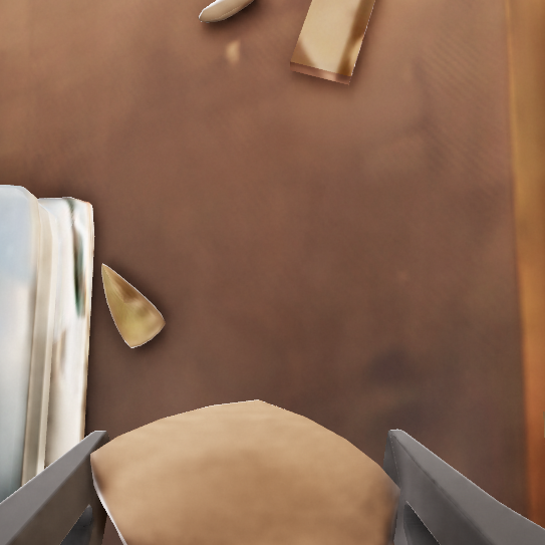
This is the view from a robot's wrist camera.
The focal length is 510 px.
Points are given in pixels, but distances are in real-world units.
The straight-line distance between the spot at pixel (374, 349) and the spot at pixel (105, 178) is 13 cm.
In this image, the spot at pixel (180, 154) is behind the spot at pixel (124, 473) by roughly 13 cm.
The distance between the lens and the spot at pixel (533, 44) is 23 cm.
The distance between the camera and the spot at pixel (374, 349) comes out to 20 cm.
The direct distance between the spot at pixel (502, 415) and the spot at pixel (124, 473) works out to 15 cm.
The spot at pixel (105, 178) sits 22 cm from the camera.
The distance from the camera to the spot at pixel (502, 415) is 19 cm.
